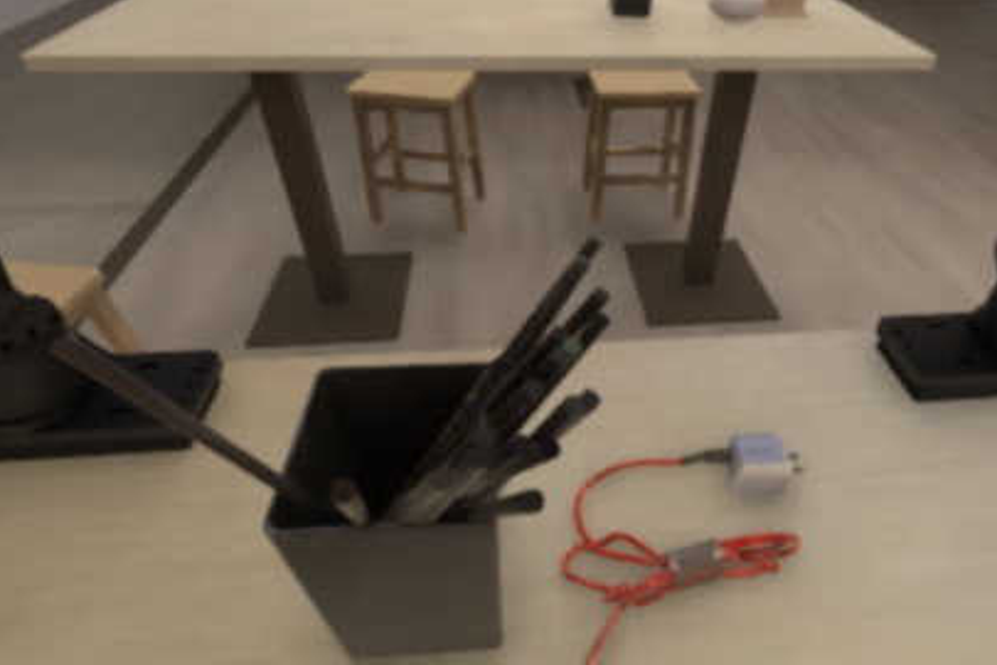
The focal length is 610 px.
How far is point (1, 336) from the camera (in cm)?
33.3
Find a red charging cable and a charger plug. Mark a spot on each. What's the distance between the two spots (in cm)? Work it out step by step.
Red charging cable: at (688, 560), depth ~ 33.3 cm
Charger plug: at (752, 466), depth ~ 37.7 cm
Offset in the image plane ~ 6.2 cm
Depth offset = 37.7 - 33.3 = 4.4 cm
Distance = sqrt(offset in the image plane**2 + depth offset**2) = sqrt(6.2**2 + 4.4**2) = 7.6 cm
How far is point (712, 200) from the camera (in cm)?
161.5
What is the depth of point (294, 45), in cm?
106.5
